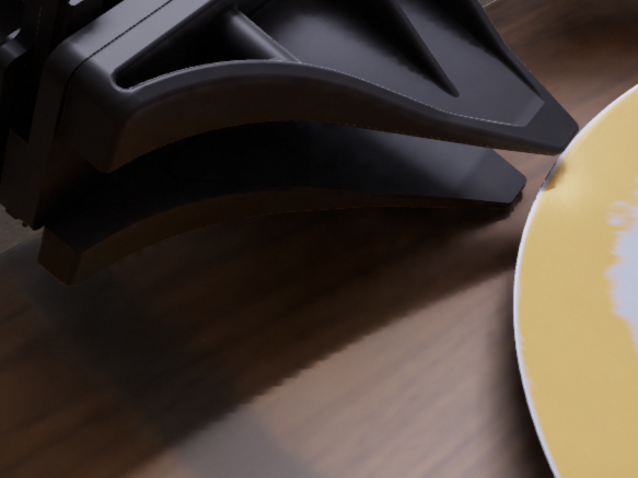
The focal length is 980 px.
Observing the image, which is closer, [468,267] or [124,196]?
[124,196]

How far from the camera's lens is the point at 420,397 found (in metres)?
0.216

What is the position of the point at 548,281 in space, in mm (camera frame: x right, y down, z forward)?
(52, 10, 218)

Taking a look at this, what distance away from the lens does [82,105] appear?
176 millimetres

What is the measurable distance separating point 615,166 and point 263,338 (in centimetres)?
10.1

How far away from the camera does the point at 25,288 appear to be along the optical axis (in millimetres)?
260

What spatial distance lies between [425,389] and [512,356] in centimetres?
2.2

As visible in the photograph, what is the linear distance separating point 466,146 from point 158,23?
107mm

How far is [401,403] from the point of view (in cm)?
21.5

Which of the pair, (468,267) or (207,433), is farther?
(468,267)

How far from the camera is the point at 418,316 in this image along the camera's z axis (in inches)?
9.24

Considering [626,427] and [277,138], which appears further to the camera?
[277,138]

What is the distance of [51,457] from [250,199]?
0.238 ft

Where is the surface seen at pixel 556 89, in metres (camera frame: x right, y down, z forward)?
(0.075, -0.047, 0.302)

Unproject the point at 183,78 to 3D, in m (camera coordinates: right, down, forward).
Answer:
(-0.025, -0.029, 0.179)

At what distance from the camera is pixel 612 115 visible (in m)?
0.260

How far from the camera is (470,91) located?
22.9 centimetres

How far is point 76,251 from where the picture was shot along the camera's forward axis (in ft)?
0.701

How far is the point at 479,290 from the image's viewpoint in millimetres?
239

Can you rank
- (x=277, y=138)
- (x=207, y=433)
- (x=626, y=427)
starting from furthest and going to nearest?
(x=277, y=138) → (x=207, y=433) → (x=626, y=427)

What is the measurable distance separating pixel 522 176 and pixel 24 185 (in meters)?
0.129

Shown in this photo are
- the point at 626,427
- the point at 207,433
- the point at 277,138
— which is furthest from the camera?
the point at 277,138

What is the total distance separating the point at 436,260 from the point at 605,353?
55mm
